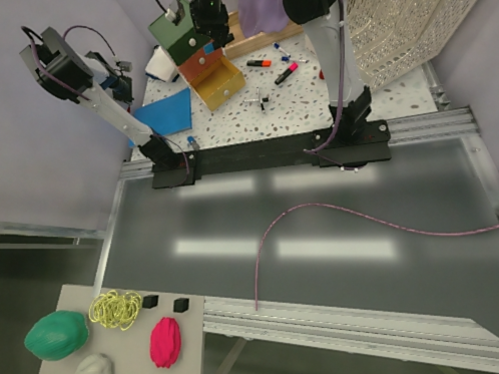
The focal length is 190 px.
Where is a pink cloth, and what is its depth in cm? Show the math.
Pixel: (163, 343)
Edges: (150, 342), (181, 342)
Size in the image = 181 - 150 = 31 px
Real size: about 8.7 cm
Distance from the camera = focal length * real size / size in the image = 190 * 8.7 / 31 = 53.3 cm
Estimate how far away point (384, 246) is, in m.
0.466
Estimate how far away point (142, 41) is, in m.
1.033
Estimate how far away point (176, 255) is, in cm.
63.0
